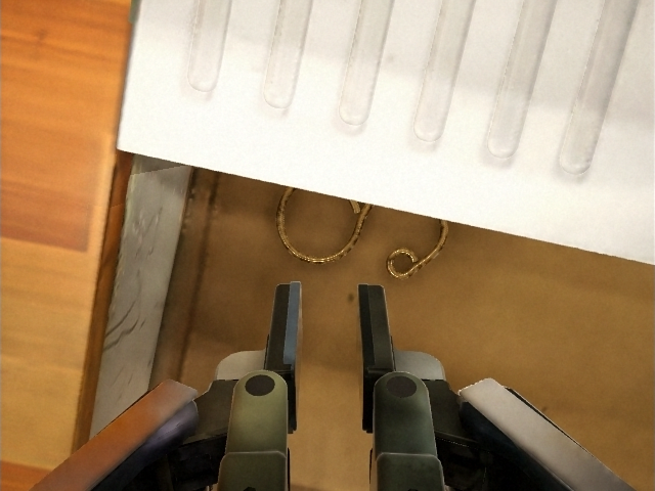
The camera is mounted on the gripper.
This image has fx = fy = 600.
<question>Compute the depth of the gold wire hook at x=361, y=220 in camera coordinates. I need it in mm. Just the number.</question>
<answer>250</answer>
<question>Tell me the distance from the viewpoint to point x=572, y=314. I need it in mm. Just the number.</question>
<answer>251</answer>
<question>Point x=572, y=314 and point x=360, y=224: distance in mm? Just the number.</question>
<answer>96</answer>
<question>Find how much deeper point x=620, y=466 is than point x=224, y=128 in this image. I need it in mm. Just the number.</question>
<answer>109</answer>
